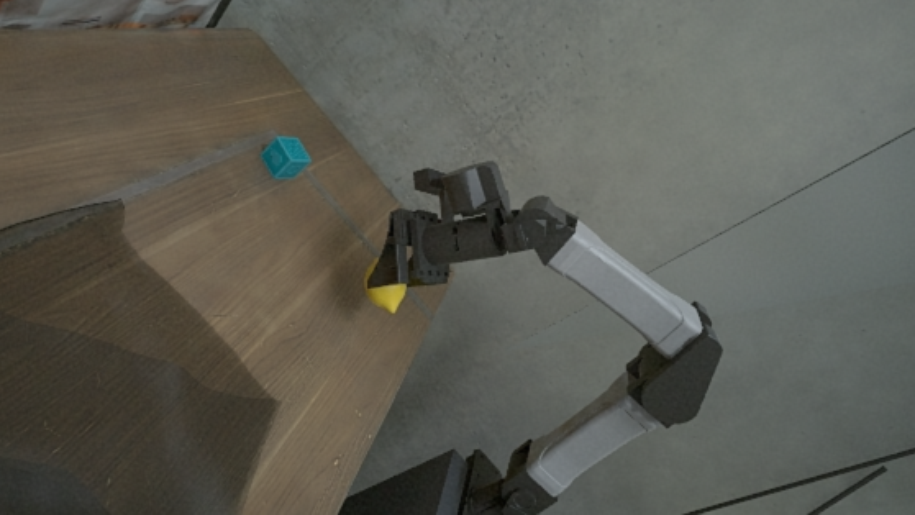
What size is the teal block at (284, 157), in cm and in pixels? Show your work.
True span ~ 7.8 cm
Opposite edges: (270, 172), (300, 142)
Span in the image = sqrt((300 - 270)**2 + (172 - 142)**2) = 42 px
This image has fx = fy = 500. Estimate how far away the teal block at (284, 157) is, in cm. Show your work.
Distance from the camera = focal length * true span / span in the image = 500 * 7.8 / 42 = 92.9 cm
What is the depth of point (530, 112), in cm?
103.5
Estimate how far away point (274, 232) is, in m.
0.808
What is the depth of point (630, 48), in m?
0.944
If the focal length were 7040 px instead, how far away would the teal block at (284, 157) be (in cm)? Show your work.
Distance from the camera = focal length * true span / span in the image = 7040 * 7.8 / 42 = 1307.4 cm
